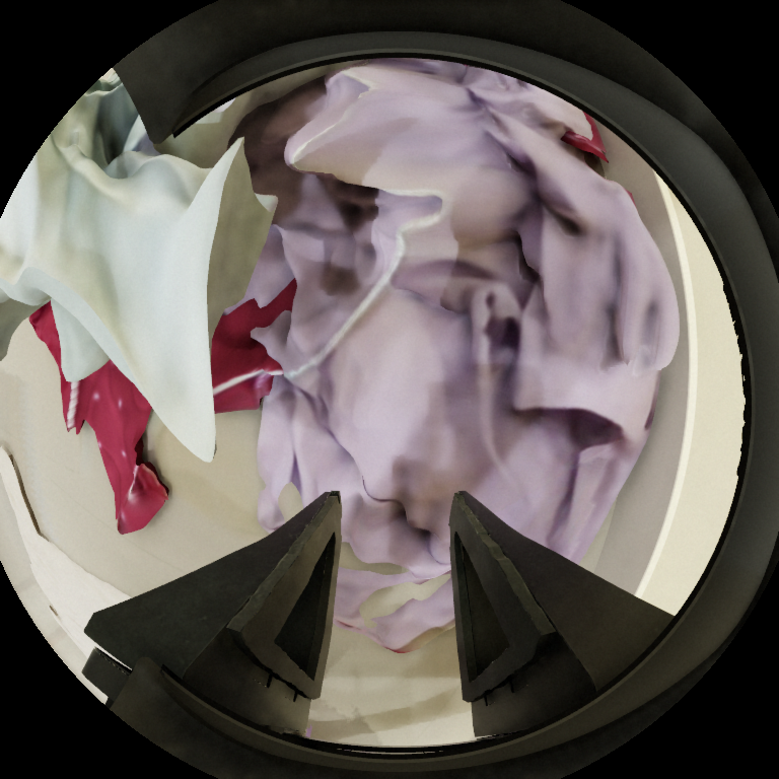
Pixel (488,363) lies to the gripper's right.
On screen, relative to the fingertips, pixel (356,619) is lower.
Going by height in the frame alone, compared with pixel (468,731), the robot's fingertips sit higher.
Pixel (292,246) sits 16.2 cm from the gripper's fingertips.
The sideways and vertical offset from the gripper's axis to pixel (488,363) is 5.1 cm right and 2.6 cm up.
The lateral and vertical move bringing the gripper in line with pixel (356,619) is 3.2 cm left and 19.1 cm down.
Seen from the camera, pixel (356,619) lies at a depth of 20.1 cm.
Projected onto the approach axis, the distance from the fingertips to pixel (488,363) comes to 8.1 cm.
